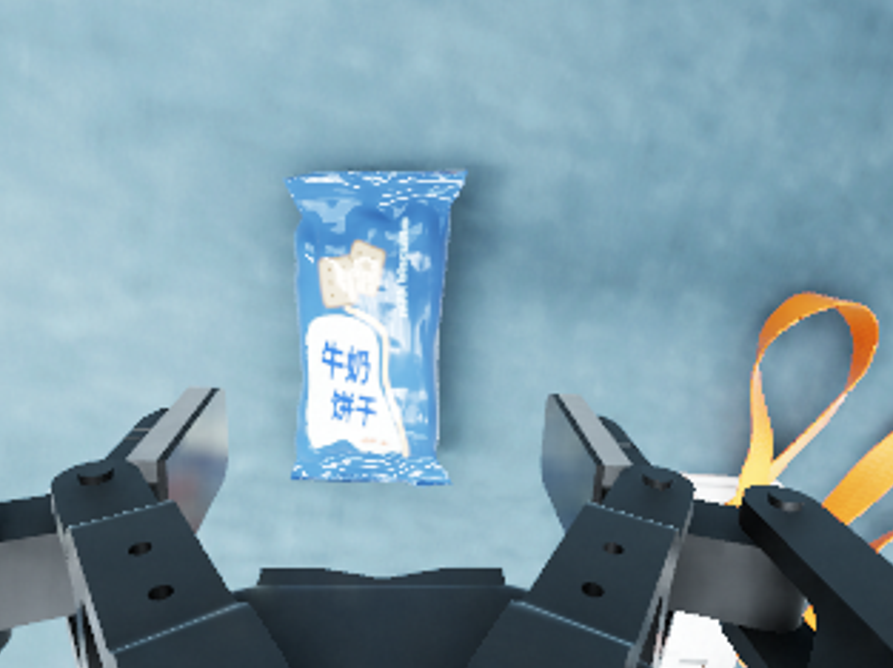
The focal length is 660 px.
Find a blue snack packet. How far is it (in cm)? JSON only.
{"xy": [383, 346], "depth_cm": 21.6}
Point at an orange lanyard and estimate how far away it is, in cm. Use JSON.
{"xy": [843, 503], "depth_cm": 27.7}
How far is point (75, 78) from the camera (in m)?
0.218
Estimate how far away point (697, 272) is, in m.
0.253
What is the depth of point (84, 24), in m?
0.213
